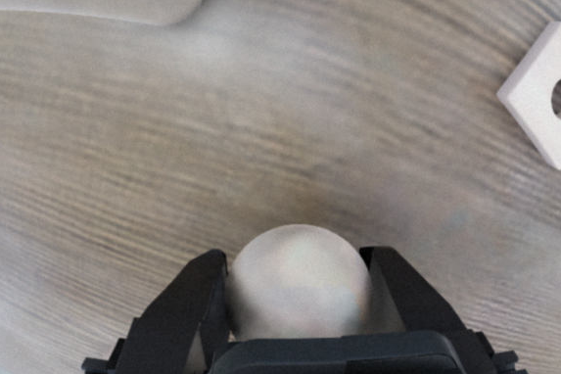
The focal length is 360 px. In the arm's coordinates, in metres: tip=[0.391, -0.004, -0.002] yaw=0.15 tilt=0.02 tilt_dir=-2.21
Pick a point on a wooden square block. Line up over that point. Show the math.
Wooden square block: at (528, 102)
Going straight down, the gripper lands at: (294, 225)
Offset right in the picture ≈ 0.085 m
Offset up in the picture ≈ 0.055 m
Picture right, in the arm's axes = (cos(yaw), sin(yaw)) = (cos(0.15), sin(0.15)) = (0.989, 0.149)
Picture up, in the arm's axes = (-sin(yaw), cos(yaw)) = (-0.149, 0.989)
Move = offset right × picture right + offset up × picture up = 0.085 × (0.989, 0.149) + 0.055 × (-0.149, 0.989) = (0.076, 0.067) m
New position = tip + move = (0.391, -0.004) + (0.076, 0.067) = (0.467, 0.063) m
Length of the move = √(0.076² + 0.067²) = 0.101 m
Lined up before moving (within 0.02 m)? 0.101 ≥ 0.02, so no
